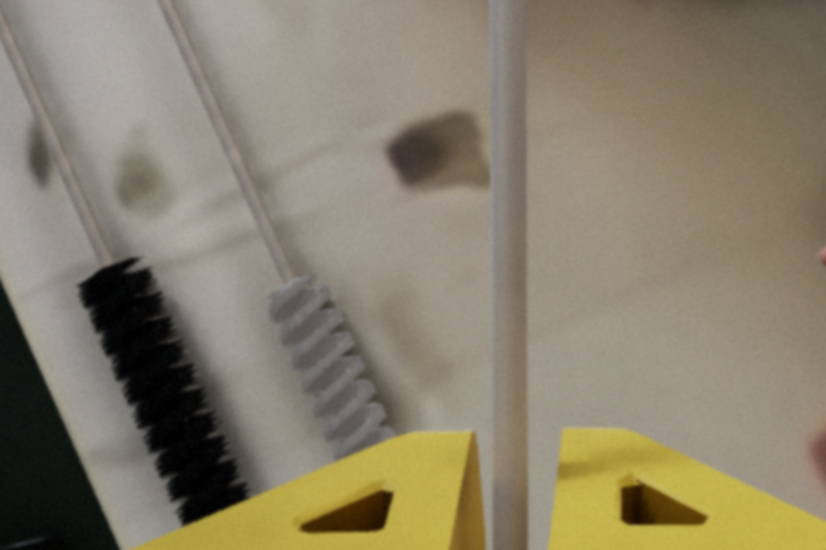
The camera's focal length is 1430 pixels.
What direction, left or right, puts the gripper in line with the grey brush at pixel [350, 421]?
left
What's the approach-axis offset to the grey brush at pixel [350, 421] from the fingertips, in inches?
2.7 inches
